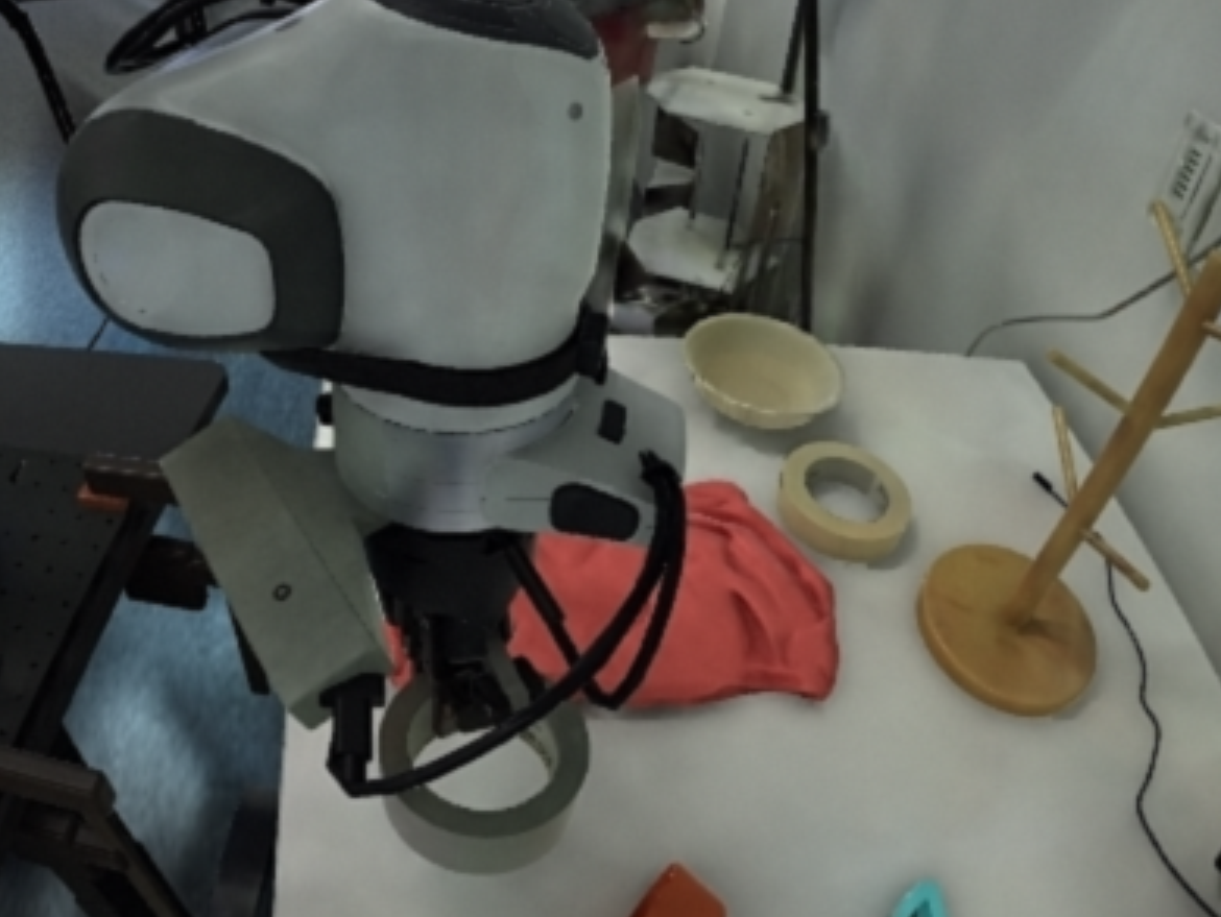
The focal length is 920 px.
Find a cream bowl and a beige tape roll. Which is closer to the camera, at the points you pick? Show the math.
Cream bowl: at (765, 373), depth ≈ 85.4 cm
Beige tape roll: at (812, 461), depth ≈ 73.4 cm
Compare the depths: 73.4 < 85.4
Closer to the camera: beige tape roll
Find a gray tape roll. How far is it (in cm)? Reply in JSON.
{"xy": [468, 846], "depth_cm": 40.9}
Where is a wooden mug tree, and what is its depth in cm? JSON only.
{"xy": [965, 608], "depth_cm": 65.3}
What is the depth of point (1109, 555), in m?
0.520
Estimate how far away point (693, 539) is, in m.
0.651
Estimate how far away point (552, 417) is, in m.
0.301
